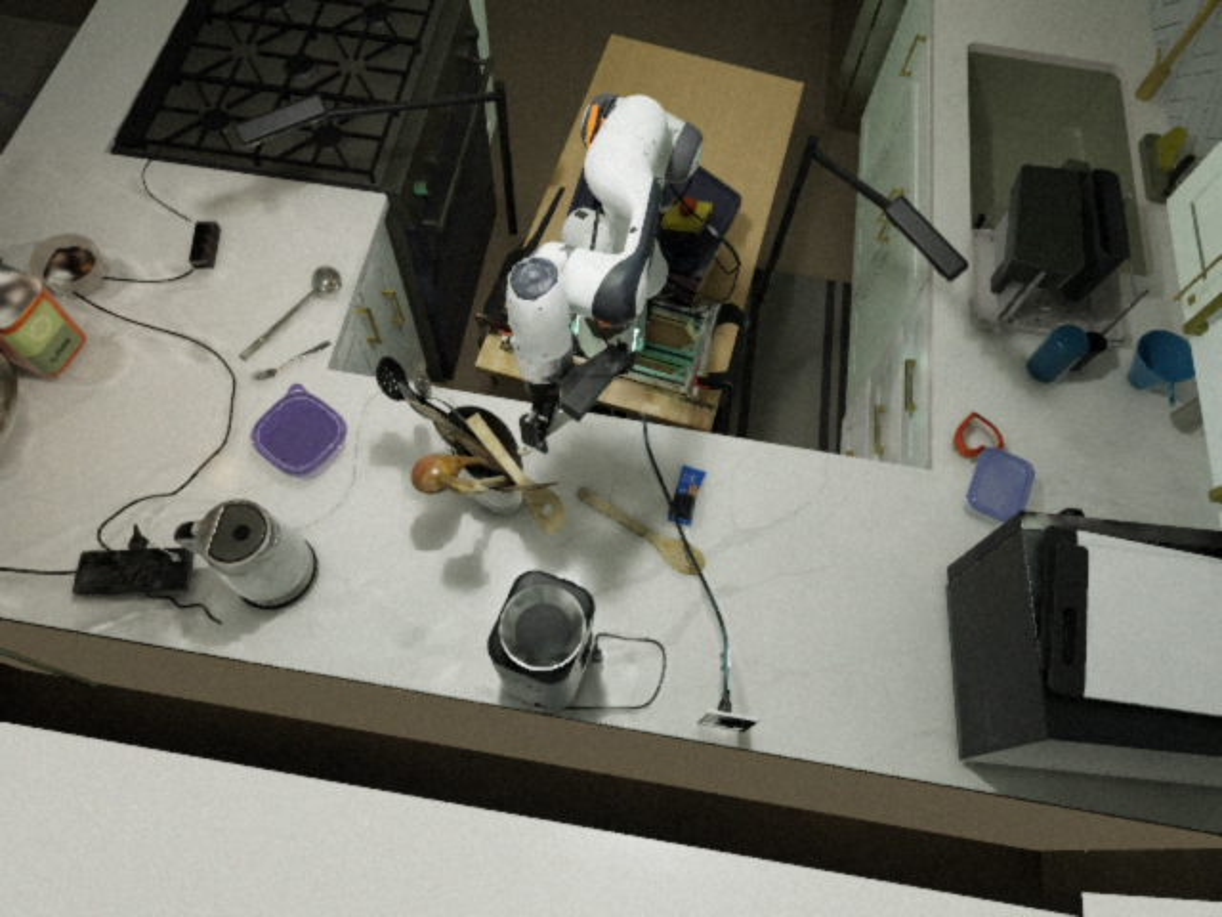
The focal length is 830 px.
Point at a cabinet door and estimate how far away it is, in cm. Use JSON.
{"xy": [871, 318], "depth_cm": 263.0}
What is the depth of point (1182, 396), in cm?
189.6
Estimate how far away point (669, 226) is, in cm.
197.2
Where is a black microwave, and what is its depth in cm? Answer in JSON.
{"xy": [1003, 688], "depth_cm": 138.9}
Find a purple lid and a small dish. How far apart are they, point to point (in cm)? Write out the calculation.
Purple lid: at (275, 434), depth ≈ 169.5 cm
Small dish: at (84, 283), depth ≈ 185.5 cm
Offset across the image ≈ 59.5 cm
Depth offset = 185.5 − 169.5 = 16.0 cm
Distance = √(offset across the image² + depth offset²) = √(59.5² + 16.0²) = 61.6 cm
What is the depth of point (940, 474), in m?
1.783
